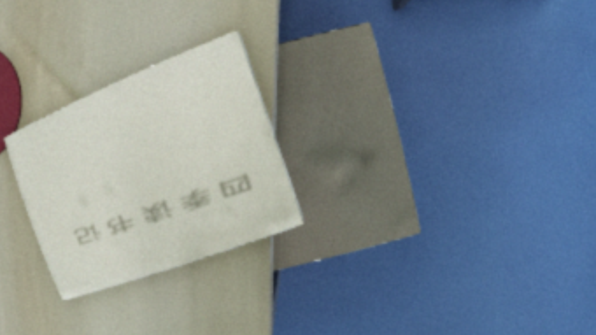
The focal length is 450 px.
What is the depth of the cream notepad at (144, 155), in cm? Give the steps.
True span ≈ 12.5 cm
Endpoints: (119, 80), (182, 264)
Apparent span = √((182 - 119)² + (264 - 80)²) = 194 px
Depth = focal length · true span / apparent span = 450 · 12.5 / 194 = 29.0 cm
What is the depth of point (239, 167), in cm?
27.5
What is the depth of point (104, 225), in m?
0.277
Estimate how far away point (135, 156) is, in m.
0.275
